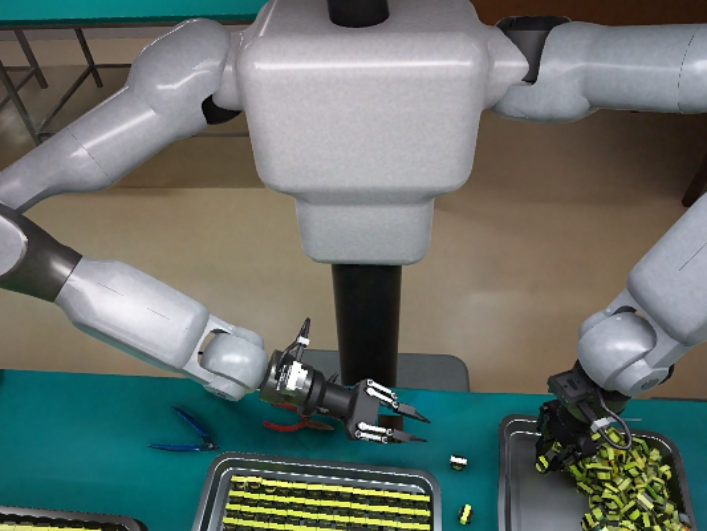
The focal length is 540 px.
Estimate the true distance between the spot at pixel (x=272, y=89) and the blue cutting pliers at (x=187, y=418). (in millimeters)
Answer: 621
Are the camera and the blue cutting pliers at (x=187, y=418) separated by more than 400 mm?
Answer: Yes
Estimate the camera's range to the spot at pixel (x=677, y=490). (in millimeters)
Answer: 856
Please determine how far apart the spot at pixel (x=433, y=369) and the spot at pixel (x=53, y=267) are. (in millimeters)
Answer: 1186
